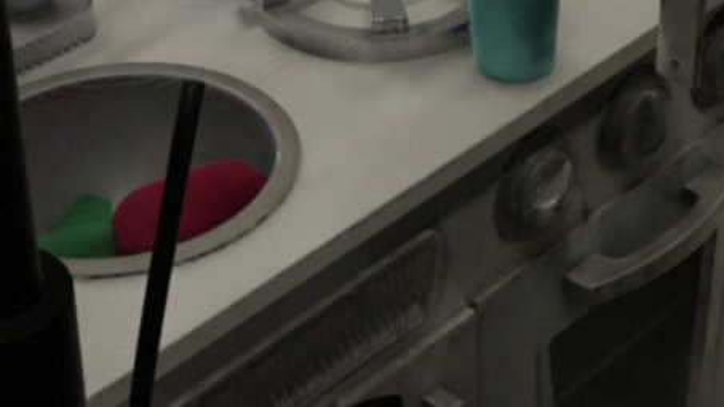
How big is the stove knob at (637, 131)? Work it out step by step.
Real size ≈ 3.9 cm
Opposite edges: (628, 160), (653, 86)
Size in the image = √((653 − 628)² + (160 − 86)²) = 78 px
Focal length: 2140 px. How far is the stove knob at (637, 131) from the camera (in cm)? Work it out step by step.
Distance from the camera = focal length × real size / size in the image = 2140 × 3.9 / 78 = 107.0 cm
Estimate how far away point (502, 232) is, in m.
0.999
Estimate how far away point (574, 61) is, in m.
1.006
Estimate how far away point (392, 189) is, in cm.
92.2
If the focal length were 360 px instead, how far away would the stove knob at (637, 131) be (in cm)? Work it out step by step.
Distance from the camera = focal length × real size / size in the image = 360 × 3.9 / 78 = 18.0 cm
